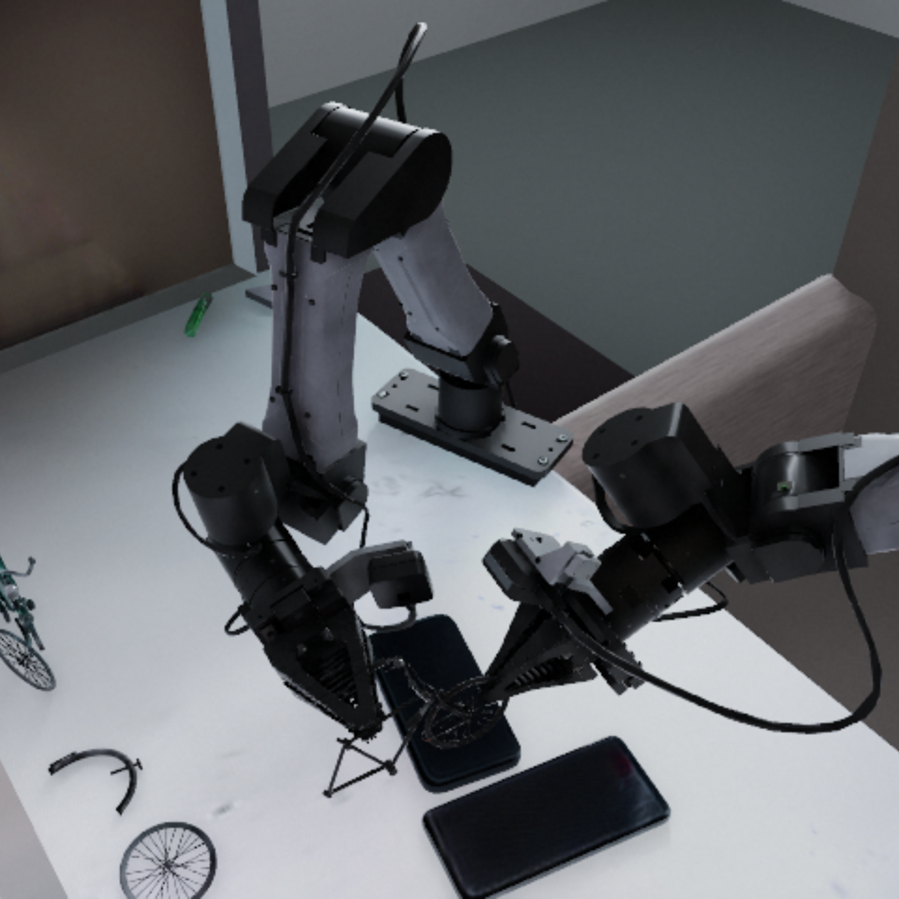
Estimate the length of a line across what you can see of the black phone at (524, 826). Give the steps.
Real span ≈ 16.7 cm
Opposite edges: (440, 864), (646, 772)
Span in pixels = √((646 - 440)² + (864 - 772)²) = 226 px
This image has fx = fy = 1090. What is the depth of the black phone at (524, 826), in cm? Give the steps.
Distance from the camera = focal length × real span / span in pixels = 1090 × 16.7 / 226 = 80.5 cm
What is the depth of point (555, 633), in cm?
73.0
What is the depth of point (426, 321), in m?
0.920
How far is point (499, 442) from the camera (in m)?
1.048
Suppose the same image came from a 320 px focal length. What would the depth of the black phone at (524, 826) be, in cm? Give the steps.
Distance from the camera = focal length × real span / span in pixels = 320 × 16.7 / 226 = 23.6 cm
